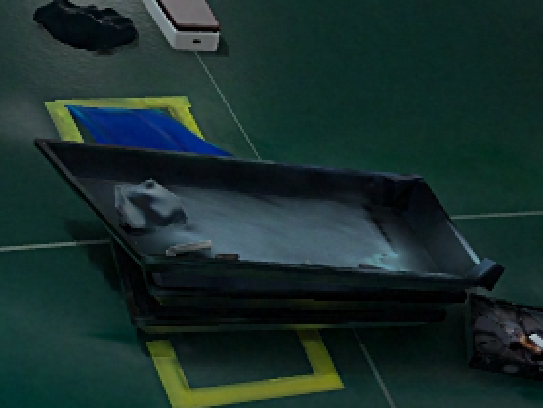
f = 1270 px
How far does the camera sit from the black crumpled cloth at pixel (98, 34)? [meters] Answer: 1.8 m
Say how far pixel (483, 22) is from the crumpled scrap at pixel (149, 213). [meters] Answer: 0.9 m
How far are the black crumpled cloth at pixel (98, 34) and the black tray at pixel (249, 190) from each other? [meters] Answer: 0.4 m
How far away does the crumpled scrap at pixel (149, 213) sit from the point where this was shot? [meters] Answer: 1.3 m
